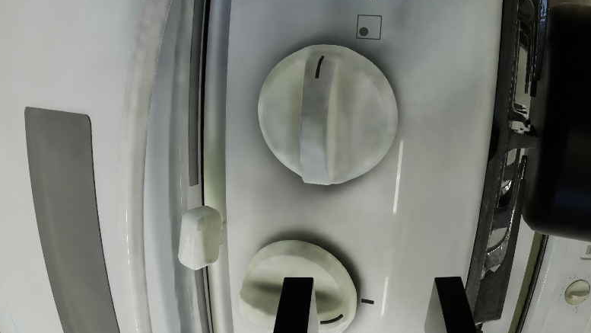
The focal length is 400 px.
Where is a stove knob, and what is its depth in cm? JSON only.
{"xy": [322, 127], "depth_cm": 13.7}
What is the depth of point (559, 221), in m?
0.237
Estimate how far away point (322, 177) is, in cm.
14.8
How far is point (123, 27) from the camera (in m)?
0.210
